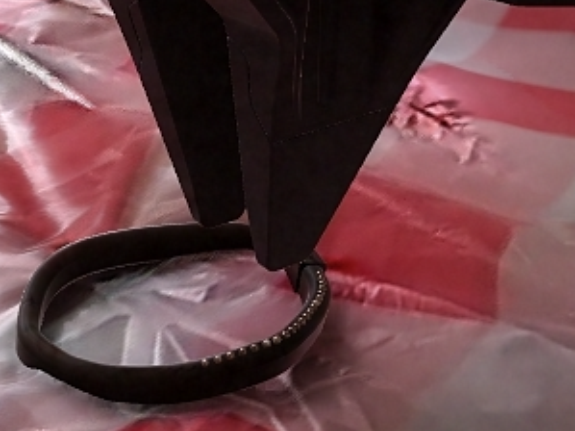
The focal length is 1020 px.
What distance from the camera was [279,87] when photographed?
0.168m

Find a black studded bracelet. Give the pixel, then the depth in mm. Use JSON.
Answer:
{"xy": [91, 376], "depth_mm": 221}

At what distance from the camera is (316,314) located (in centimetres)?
24.1

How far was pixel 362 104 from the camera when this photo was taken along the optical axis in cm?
18.6

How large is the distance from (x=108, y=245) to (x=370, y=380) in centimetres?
7.9

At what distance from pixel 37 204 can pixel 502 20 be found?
0.813 feet

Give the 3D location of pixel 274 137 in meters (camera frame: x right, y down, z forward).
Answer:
(-0.003, -0.013, 0.176)

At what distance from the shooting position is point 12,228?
0.959 ft

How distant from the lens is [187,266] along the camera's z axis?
10.86 inches

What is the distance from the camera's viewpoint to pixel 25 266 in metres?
0.273

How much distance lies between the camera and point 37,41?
449 millimetres

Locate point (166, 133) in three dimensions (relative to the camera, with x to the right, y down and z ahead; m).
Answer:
(-0.025, -0.017, 0.211)

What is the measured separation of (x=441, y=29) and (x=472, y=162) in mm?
171

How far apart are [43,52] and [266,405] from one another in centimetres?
26.2

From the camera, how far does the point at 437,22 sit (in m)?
0.183
